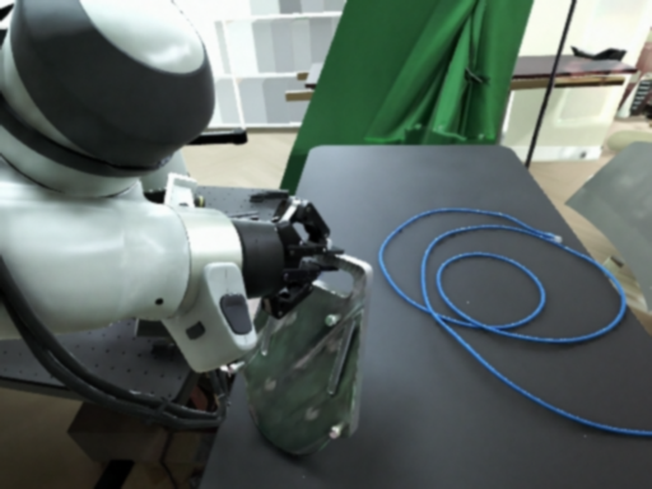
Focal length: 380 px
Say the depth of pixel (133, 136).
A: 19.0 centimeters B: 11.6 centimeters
A
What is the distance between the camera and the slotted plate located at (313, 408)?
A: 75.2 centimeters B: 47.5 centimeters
B
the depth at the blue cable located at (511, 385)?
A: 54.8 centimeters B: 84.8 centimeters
A
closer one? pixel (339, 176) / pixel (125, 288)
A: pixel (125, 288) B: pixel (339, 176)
A
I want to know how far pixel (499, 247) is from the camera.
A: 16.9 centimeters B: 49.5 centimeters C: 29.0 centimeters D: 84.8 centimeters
D
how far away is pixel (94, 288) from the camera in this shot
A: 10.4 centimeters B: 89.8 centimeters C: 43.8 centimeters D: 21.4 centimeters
D
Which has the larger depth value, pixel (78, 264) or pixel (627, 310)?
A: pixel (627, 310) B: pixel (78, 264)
A
